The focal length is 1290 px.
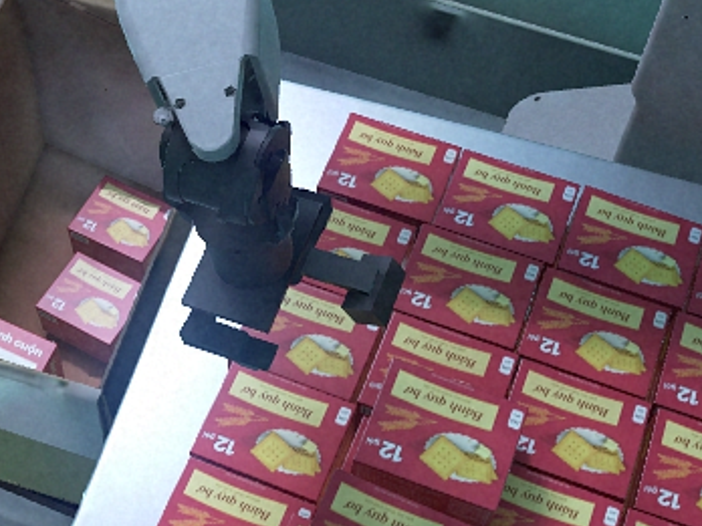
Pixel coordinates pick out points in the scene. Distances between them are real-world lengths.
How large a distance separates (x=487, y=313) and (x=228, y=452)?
251 mm

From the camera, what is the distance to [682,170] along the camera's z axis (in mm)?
1405

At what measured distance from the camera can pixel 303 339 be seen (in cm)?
107.7

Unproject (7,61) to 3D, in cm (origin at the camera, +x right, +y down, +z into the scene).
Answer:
(-40.9, -24.1, 151.6)

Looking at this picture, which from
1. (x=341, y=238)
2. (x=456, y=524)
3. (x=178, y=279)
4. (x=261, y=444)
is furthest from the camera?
(x=178, y=279)

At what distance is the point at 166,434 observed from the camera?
3.784 feet

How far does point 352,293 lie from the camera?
86.2 centimetres

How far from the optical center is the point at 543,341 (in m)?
1.089

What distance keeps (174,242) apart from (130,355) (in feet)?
0.476

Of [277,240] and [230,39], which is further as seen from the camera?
[277,240]

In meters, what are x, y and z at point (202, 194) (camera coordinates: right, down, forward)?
(-0.088, -0.041, 0.763)

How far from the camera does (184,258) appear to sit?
1252 millimetres

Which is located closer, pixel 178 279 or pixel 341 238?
pixel 341 238

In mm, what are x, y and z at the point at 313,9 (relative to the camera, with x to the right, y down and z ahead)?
(-68, -458, 2342)

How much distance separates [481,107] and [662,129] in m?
1.052

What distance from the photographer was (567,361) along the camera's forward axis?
1.081 meters

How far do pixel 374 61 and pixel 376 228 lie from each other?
1.304 m

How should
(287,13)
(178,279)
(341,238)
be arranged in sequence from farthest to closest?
1. (287,13)
2. (178,279)
3. (341,238)

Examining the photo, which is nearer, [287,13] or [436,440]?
[436,440]

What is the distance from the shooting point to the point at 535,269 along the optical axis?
1.125m

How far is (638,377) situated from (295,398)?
0.925ft

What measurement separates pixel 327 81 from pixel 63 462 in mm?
1226

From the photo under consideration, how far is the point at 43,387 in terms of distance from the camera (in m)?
1.195
